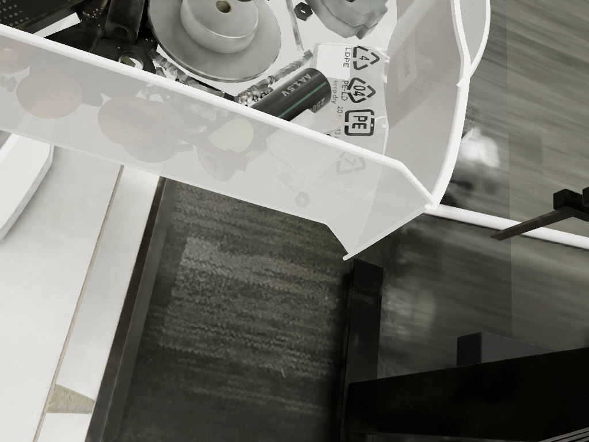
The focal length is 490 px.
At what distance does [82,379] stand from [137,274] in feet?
0.395

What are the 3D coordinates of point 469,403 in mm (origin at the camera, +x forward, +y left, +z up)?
(625, -222, -232)

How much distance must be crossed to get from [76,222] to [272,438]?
0.857 meters

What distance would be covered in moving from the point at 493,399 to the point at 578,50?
1.607 m

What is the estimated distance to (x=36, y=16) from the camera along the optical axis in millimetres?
133

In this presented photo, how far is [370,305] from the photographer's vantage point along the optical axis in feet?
3.563

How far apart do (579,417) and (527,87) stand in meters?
1.369

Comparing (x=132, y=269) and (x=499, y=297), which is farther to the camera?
(x=499, y=297)

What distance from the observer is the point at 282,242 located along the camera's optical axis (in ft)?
3.733

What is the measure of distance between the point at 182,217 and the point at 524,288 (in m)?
0.901

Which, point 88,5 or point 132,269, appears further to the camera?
point 132,269

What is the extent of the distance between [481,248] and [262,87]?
49.26 inches

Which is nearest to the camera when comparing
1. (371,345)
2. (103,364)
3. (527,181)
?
(103,364)

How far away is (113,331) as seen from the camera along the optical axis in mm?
510

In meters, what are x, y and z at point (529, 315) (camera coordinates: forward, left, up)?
(1.271, -0.608, -0.245)

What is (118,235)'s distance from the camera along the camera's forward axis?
1.788 ft

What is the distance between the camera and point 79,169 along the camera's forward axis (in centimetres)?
25.2

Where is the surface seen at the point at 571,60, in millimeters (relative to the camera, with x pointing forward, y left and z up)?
(1708, -963, 559)

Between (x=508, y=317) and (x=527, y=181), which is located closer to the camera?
(x=508, y=317)

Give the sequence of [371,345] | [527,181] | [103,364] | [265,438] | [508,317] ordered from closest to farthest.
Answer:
[103,364], [265,438], [371,345], [508,317], [527,181]

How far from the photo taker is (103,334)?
0.506 m

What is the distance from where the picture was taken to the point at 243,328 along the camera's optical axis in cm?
104.0

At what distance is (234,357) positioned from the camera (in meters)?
1.014
